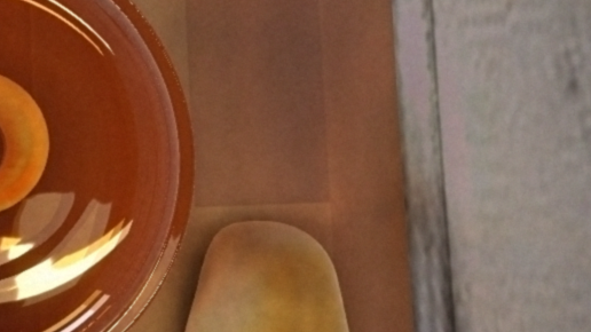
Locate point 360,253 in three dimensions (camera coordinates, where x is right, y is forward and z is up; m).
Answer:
(0.013, 0.211, -0.018)

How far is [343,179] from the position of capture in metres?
0.211

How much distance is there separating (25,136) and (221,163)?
0.049 meters

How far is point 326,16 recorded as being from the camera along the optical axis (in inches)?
8.39

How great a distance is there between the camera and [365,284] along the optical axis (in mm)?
211

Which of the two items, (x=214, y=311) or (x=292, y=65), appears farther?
(x=292, y=65)

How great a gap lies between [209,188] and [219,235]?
0.039 ft

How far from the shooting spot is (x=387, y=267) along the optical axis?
21.4 centimetres

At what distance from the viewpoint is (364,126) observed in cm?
21.4

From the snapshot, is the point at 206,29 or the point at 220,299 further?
the point at 206,29

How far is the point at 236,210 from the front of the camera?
0.200 m

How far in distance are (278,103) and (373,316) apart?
0.049 m

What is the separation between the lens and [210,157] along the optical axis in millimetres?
199

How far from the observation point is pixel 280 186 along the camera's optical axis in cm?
20.5

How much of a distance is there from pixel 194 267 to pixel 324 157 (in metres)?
0.036

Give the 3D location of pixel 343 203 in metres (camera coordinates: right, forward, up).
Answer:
(0.010, 0.211, -0.008)

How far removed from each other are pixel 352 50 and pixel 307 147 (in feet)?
0.078

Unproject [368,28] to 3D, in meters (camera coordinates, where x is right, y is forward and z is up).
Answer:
(0.016, 0.217, 0.030)

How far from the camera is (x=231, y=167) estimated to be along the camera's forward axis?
7.90 inches

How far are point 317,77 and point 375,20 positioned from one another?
1.9cm
